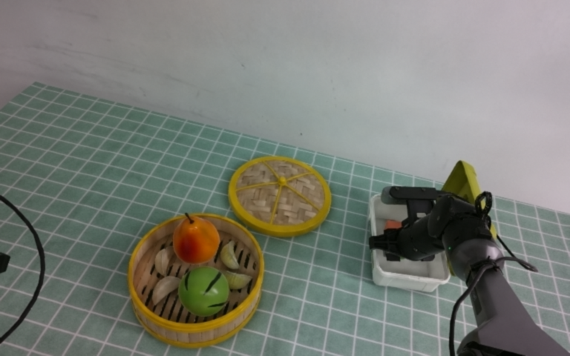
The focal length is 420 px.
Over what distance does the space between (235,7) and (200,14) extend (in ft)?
0.266

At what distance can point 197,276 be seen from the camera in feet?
2.056

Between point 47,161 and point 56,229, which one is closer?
point 56,229

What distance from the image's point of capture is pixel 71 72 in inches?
41.08

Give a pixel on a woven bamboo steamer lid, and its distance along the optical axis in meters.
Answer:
(280, 210), 0.835 meters

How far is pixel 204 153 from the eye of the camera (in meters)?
0.965

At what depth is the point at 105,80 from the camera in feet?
3.400

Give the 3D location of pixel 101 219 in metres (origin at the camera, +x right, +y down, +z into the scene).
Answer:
(-0.352, 0.080, 0.800)

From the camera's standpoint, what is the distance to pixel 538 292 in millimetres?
797

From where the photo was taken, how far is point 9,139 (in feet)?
3.037

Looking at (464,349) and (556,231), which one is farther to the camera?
(556,231)

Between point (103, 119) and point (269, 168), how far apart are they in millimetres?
435

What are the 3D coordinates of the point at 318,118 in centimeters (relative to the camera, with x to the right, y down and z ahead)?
(7.8, -13.8, 96.4)

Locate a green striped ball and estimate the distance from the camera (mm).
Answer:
[198,292], 614 mm

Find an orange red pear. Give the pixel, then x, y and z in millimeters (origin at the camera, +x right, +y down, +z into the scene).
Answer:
(199, 248), at (-140, 115, 684)

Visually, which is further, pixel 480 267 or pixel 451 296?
pixel 451 296

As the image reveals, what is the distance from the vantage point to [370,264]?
79.8cm

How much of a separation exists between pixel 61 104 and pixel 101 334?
0.627m

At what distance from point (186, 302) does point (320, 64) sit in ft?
1.766

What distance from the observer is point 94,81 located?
104.6 cm
